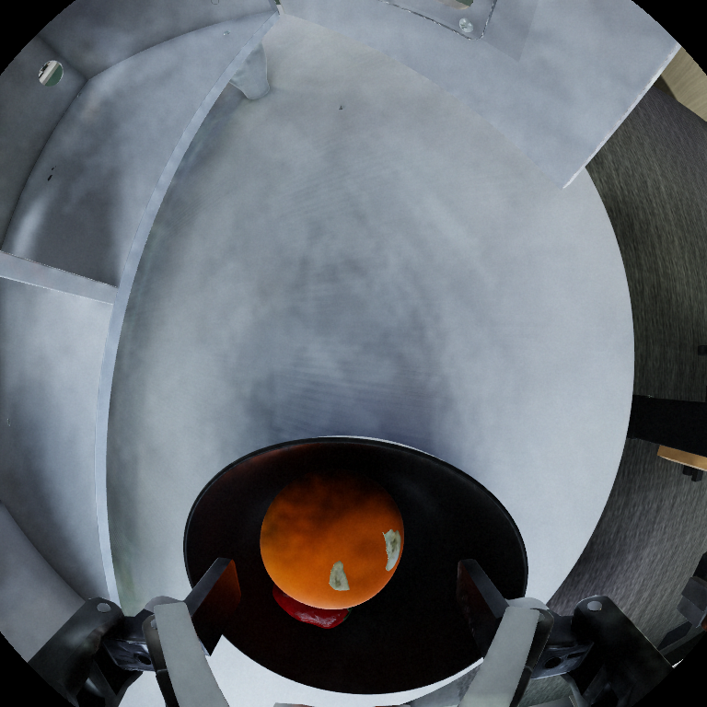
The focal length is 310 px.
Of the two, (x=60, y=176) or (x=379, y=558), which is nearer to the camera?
(x=379, y=558)

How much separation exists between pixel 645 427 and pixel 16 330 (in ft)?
2.607

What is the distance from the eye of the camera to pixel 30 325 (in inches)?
5.29

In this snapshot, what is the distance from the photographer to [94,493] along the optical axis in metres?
0.118

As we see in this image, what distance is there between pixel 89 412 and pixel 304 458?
0.400 feet

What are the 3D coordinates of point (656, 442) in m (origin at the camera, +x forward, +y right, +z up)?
(0.309, 0.482, -0.141)

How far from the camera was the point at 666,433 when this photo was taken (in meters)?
0.292

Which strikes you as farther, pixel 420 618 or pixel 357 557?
pixel 420 618

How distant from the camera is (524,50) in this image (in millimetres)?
62

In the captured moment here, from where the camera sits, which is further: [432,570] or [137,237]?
[432,570]

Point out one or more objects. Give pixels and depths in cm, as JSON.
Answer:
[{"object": "orange fruit", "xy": [321, 536], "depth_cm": 10.9}]

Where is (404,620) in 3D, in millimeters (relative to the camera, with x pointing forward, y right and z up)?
(148, 33, -175)

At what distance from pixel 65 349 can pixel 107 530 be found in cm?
11.2

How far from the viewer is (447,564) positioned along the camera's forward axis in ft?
0.509

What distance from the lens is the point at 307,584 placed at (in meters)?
0.103

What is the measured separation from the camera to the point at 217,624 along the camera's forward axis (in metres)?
0.069

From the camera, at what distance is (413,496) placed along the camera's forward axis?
0.546ft

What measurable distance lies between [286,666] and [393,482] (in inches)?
5.50
